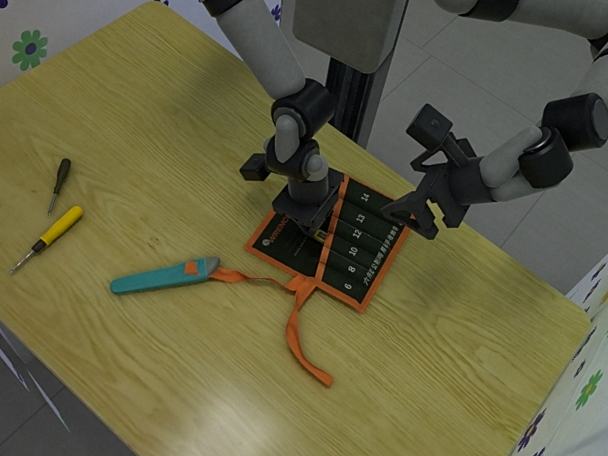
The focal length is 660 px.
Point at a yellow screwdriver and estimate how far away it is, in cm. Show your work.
Position in the image: (56, 229)
Edge pixels: (9, 273), (80, 207)
Size in the image = √((80 - 9)² + (273 - 207)²) = 97 px
Physical size ≈ 13.5 cm
Distance from the camera = focal length × physical size / size in the image = 660 × 13.5 / 97 = 91.9 cm
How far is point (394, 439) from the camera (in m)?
0.890
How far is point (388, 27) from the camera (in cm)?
105.7
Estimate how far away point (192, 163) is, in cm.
108.0
